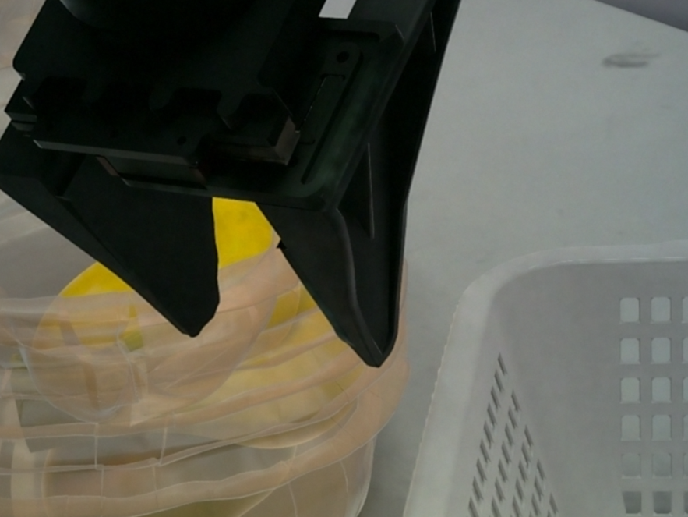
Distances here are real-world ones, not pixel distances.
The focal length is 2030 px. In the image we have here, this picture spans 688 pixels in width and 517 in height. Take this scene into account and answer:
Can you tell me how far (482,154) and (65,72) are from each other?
566 mm

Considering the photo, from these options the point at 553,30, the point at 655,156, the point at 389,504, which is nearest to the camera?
the point at 389,504

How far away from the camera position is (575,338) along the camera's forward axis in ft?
2.27

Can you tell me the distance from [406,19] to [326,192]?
5.2 centimetres

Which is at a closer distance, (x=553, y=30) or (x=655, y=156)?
(x=655, y=156)

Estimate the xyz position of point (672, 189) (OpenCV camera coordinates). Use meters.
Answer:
(0.158, -0.033, 0.976)

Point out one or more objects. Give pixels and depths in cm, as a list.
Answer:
- white plastic basket (538,303): 68.5 cm

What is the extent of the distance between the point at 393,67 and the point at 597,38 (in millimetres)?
709

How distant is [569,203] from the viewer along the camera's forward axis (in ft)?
3.19

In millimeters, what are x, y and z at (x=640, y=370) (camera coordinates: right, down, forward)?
(101, 38, 691)

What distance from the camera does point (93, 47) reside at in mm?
485

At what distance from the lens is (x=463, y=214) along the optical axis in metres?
0.97

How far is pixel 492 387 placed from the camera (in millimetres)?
643

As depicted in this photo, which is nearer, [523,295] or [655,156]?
[523,295]

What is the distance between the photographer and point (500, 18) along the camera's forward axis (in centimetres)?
120.6

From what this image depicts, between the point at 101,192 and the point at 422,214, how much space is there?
0.47 metres

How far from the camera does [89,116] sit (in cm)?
48.1

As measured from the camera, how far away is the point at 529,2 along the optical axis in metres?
1.23
